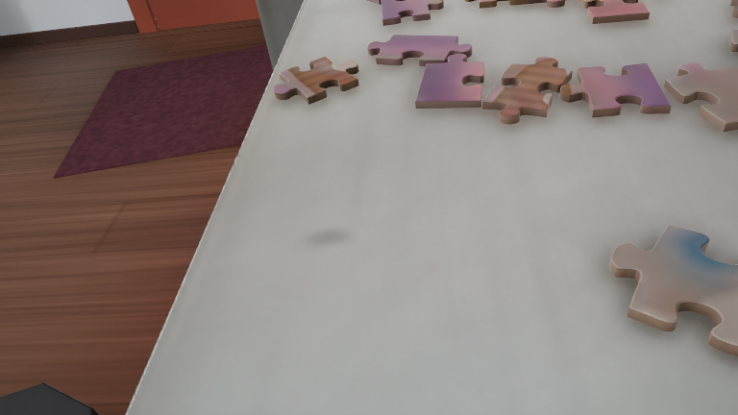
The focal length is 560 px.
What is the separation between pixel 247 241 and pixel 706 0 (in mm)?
149

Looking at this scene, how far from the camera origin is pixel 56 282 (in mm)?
1190

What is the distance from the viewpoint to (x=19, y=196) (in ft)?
4.872

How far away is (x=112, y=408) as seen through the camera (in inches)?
36.29

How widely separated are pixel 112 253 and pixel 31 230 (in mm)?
278

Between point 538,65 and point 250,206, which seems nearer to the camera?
point 250,206

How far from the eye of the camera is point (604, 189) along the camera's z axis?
0.338ft

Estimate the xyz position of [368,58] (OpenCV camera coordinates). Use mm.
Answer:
(0, -43, 163)

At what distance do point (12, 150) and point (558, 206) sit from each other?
1960 millimetres

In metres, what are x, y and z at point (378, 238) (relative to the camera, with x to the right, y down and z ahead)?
(0.002, 0.006, 0.101)

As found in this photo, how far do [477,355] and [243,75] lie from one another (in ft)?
6.303

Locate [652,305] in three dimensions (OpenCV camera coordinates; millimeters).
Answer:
(40, 14, 78)

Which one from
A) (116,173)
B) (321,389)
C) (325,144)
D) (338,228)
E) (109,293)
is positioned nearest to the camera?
(321,389)

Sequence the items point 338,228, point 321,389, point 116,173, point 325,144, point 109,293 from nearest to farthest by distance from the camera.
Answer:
point 321,389 → point 338,228 → point 325,144 → point 109,293 → point 116,173

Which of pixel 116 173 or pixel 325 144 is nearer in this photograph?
pixel 325 144

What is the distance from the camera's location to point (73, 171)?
1538 millimetres

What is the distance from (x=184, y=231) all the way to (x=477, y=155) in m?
1.234

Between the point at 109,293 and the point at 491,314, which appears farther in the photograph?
the point at 109,293

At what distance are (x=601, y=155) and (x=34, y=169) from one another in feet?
5.856

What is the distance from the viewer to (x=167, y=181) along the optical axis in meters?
1.446

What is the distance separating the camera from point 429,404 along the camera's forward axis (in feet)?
0.242

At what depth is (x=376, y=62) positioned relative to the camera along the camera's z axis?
0.160 metres

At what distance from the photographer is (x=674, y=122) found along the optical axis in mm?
117
